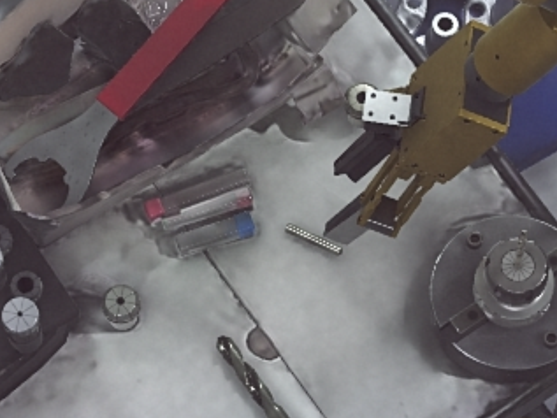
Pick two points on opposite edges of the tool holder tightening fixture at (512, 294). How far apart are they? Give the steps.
Physical span ≈ 13.6 cm
Edge pixels: (512, 214), (512, 382)
Apparent span = 382 - 214 = 168 px
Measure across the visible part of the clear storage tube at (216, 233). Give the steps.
Physical span ≈ 6.5 cm
Edge pixels: (176, 247), (252, 222)
Apparent span = sqrt((252 - 176)^2 + (247 - 222)^2) = 80 px
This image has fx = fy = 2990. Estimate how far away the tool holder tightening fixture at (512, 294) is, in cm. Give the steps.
Depth = focal length * physical span / apparent span = 2990 * 13.6 / 168 = 242.0 cm
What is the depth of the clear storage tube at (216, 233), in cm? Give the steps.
Depth = focal length * physical span / apparent span = 2990 * 6.5 / 80 = 242.9 cm
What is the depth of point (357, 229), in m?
2.293
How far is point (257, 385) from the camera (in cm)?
237.6
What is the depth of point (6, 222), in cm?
241.4
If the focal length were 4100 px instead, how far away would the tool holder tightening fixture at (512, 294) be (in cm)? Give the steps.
Depth = focal length * physical span / apparent span = 4100 * 13.6 / 168 = 331.9 cm
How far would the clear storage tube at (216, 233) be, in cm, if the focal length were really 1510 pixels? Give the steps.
Depth = focal length * physical span / apparent span = 1510 * 6.5 / 80 = 122.7 cm
